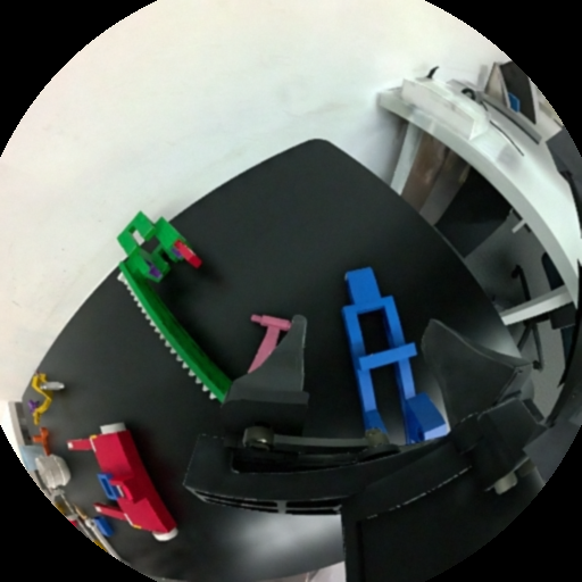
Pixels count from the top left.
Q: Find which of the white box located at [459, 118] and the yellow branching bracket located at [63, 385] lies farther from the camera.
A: yellow branching bracket
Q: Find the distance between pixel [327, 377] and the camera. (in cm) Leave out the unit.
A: 22.0
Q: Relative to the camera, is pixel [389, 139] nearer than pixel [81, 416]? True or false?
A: False
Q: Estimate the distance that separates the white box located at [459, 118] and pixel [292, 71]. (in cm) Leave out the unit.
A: 27.3
